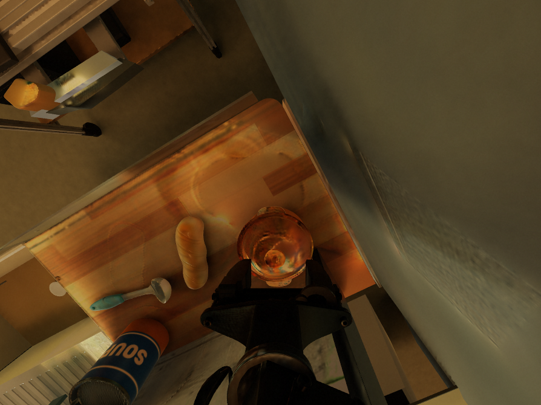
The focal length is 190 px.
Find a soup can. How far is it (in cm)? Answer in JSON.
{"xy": [109, 391], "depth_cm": 21.8}
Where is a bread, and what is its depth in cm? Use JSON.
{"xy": [189, 249], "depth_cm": 23.7}
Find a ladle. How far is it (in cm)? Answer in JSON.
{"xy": [156, 287], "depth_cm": 27.1}
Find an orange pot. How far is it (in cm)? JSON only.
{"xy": [267, 209], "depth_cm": 21.5}
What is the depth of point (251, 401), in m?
0.075
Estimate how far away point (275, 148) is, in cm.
23.7
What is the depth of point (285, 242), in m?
0.209
